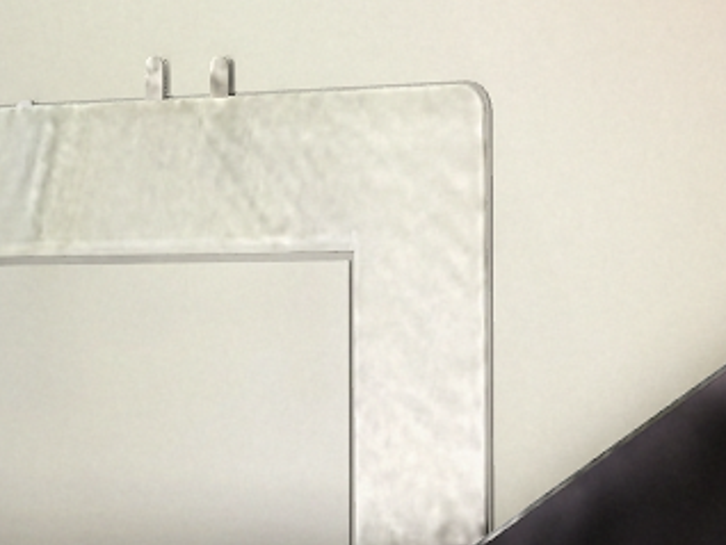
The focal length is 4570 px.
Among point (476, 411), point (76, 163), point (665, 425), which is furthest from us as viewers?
point (76, 163)

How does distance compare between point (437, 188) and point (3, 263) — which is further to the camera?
point (3, 263)

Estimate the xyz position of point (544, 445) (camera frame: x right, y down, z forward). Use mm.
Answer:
(22, 21, 557)

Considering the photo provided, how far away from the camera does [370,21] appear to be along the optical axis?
578 millimetres

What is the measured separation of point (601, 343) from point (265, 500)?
0.197ft

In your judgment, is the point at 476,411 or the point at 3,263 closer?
the point at 476,411

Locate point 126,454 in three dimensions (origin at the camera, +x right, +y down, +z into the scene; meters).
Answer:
(-0.031, 0.024, 0.607)

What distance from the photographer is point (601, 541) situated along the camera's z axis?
0.531m

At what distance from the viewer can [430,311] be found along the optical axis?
1.865 ft

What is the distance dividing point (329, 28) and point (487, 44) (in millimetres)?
27

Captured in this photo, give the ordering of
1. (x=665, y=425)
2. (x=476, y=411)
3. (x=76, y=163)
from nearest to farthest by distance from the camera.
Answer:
1. (x=665, y=425)
2. (x=476, y=411)
3. (x=76, y=163)

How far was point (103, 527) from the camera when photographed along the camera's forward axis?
61.0 centimetres

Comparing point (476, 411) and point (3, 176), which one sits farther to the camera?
point (3, 176)

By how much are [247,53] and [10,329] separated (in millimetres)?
58

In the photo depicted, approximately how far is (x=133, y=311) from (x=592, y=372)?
0.263ft

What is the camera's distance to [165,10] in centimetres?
60.4

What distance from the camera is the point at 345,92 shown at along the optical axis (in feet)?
1.899

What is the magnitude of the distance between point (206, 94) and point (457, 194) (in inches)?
1.87

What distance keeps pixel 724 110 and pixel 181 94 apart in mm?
93

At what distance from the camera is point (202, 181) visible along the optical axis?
59.7 cm

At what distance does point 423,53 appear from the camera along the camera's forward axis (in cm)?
57.1

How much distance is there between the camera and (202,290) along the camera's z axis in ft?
1.959

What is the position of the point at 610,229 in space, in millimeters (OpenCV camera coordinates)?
(30, -5, 550)
